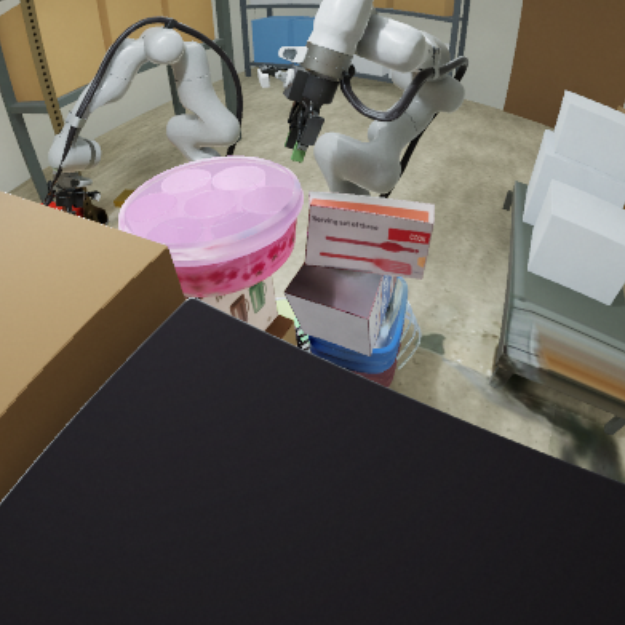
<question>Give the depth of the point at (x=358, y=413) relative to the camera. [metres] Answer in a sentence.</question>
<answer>Along the camera's viewing axis, the point at (x=358, y=413) is 0.293 m out.</answer>
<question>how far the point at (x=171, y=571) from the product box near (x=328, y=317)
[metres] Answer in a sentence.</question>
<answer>In the real scene, the point at (x=171, y=571) and the product box near (x=328, y=317) are separated by 0.430 m, point to point.</answer>
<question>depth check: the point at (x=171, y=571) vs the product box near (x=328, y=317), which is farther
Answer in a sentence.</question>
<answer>Measured from the camera, the farther of the point at (x=171, y=571) and the product box near (x=328, y=317) is the product box near (x=328, y=317).</answer>
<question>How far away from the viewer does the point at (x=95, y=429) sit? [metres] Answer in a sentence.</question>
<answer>From the look of it, the point at (x=95, y=429) is 0.277 m from the camera.</answer>
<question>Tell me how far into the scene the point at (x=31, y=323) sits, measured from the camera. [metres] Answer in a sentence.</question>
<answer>The scene depth at the point at (x=31, y=323) is 0.300 m.</answer>
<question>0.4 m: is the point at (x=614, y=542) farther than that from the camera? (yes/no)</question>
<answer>no</answer>
